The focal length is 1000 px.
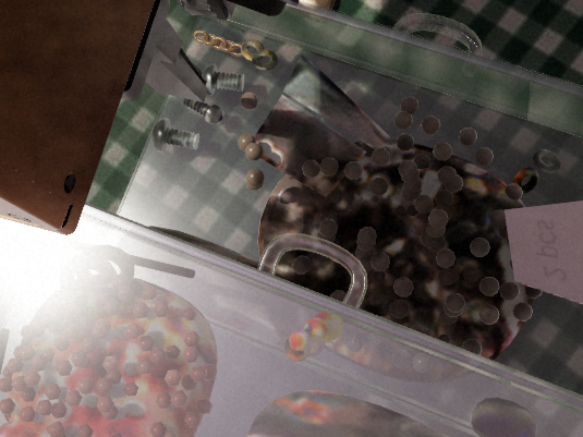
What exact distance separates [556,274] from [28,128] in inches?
6.84

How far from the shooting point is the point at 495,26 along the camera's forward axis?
34.7cm

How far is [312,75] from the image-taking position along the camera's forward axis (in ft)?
1.090

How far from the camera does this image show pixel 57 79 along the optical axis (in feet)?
0.652

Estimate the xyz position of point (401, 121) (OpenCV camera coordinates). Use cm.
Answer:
(3.5, -3.0, 31.4)

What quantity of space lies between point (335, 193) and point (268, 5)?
10.4 cm

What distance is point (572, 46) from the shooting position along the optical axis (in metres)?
0.341

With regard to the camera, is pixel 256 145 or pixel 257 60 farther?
pixel 257 60

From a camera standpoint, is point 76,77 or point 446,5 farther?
point 446,5

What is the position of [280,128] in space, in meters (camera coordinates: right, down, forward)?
(-0.004, -0.030, 0.334)

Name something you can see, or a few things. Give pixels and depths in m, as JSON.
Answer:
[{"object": "pile beads", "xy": [437, 213], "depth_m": 0.305}, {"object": "silver screw", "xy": [190, 141], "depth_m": 0.351}, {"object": "small screw", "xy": [216, 116], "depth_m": 0.351}]

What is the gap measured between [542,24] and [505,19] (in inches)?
0.50

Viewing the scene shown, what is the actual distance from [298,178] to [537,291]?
8.4 centimetres

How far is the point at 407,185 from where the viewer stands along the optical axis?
0.316 m

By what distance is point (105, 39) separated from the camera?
21.4 centimetres

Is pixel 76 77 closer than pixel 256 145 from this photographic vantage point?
Yes

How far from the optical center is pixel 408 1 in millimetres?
356

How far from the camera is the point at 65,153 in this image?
0.686 ft
